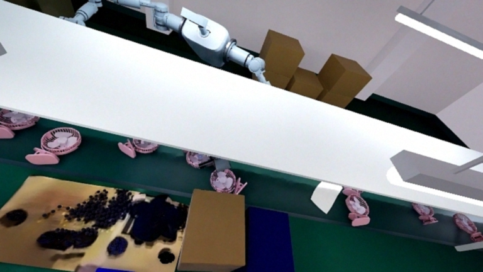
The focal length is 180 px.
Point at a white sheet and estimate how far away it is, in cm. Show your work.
Pixel: (322, 196)
Opposite edges: (315, 189), (335, 200)
Apparent size = sqrt((335 - 315)**2 + (200 - 189)**2) = 23 px
Real size ~ 16.8 cm
Distance from the camera = focal length * real size / apparent size = 180 * 16.8 / 23 = 131.5 cm
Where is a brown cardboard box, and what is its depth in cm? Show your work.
Pixel: (219, 250)
Opposite edges: (184, 229), (245, 232)
Apparent size = sqrt((245 - 184)**2 + (232 - 229)**2) = 61 px
Real size ~ 25.1 cm
Distance from the camera = focal length * real size / apparent size = 180 * 25.1 / 61 = 74.1 cm
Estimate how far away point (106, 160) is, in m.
1.045
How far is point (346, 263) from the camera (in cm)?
107.9
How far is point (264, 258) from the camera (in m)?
0.783
